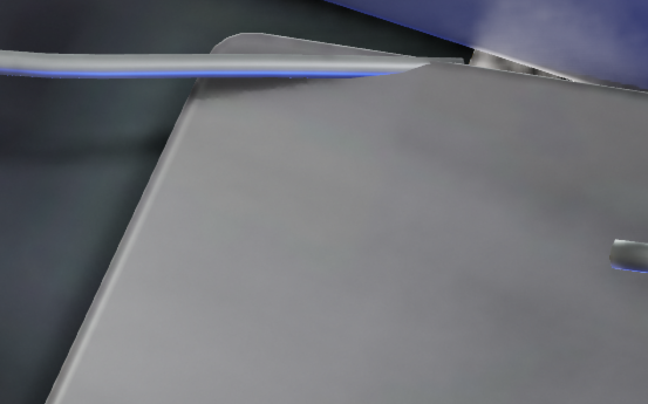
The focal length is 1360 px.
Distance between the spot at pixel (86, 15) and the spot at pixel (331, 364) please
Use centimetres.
about 7.8 centimetres
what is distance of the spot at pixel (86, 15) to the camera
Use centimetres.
about 23.3 centimetres
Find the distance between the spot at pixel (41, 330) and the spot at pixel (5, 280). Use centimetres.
about 1.0 centimetres
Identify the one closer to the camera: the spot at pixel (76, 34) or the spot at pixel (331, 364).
the spot at pixel (331, 364)
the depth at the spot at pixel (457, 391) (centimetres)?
about 19.8 centimetres
